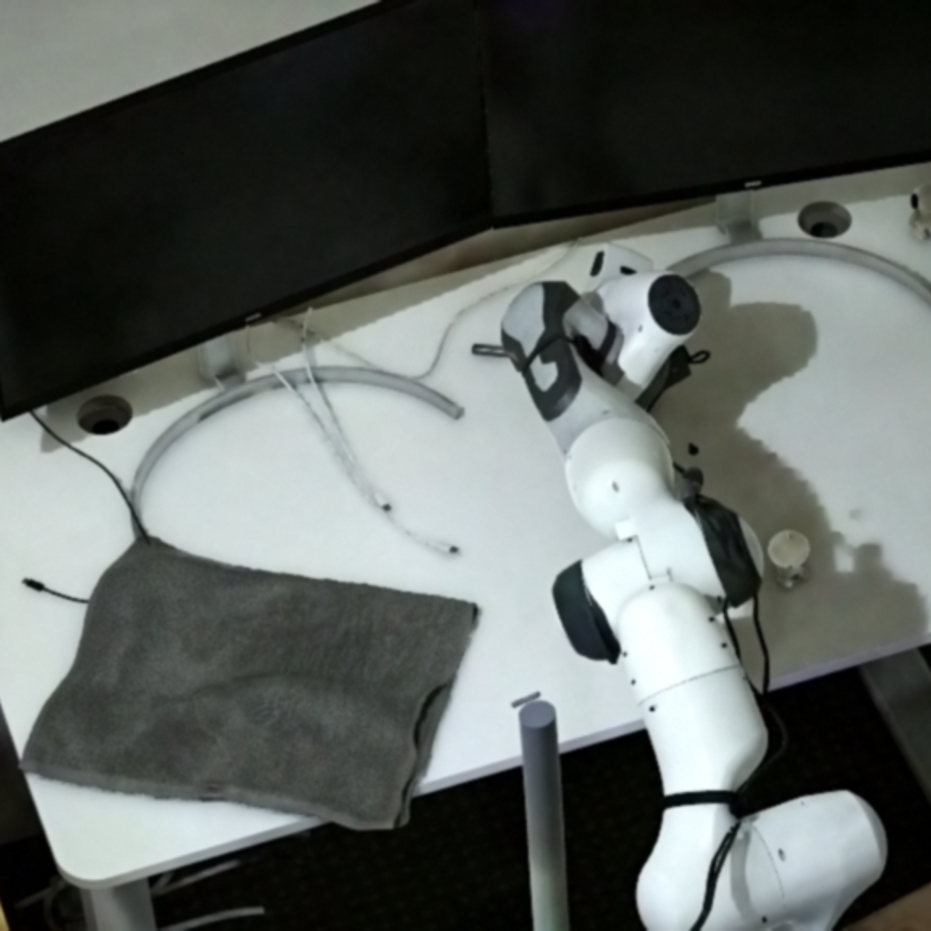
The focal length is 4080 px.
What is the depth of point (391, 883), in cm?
541.0
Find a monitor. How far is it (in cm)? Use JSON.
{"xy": [383, 159], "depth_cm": 449.7}
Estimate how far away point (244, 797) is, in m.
4.309
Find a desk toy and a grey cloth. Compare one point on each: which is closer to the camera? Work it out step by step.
Desk toy: at (923, 201), depth ≈ 483.7 cm
Grey cloth: at (314, 713), depth ≈ 438.8 cm
Depths: 438.8 < 483.7
Closer to the camera: grey cloth
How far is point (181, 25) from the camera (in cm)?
450.3
